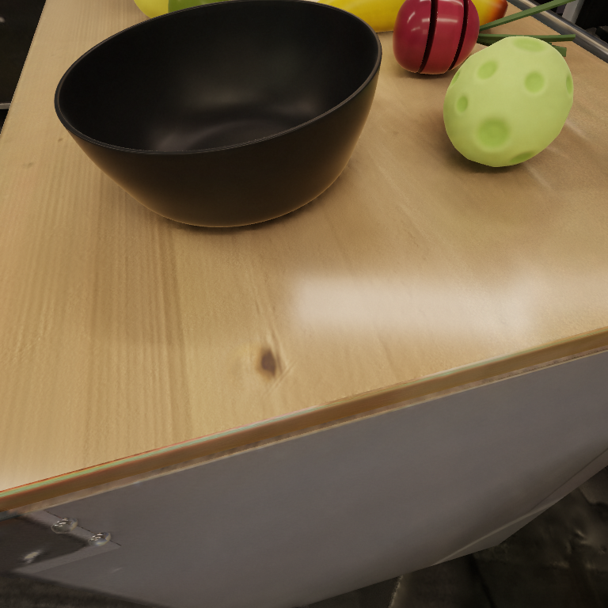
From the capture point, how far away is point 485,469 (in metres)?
0.325

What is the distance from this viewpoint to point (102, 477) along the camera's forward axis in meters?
0.178

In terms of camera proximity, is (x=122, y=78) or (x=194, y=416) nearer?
(x=194, y=416)

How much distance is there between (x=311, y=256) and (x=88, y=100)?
0.515 ft

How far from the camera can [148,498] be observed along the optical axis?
203 mm

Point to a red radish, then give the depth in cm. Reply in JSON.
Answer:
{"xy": [411, 17], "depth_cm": 30.2}

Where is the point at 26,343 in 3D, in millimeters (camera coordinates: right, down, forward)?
(-132, 19, 210)

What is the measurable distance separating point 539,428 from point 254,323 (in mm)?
198

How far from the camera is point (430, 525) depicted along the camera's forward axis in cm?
44.5

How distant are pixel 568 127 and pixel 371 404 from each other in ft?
0.743

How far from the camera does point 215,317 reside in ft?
0.689

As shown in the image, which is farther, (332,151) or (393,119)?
(393,119)

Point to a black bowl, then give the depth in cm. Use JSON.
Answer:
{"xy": [242, 135], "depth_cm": 30.0}

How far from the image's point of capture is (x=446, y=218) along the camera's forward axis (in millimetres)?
238

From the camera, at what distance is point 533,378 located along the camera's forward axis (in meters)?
0.209

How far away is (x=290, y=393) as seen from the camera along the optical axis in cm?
18.2

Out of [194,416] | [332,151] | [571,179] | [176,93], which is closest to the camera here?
[194,416]

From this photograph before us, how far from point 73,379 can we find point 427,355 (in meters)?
0.155

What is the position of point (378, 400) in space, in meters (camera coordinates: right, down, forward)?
(0.031, 0.041, 0.187)

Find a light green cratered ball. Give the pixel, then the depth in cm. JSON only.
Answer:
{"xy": [521, 108], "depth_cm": 21.7}
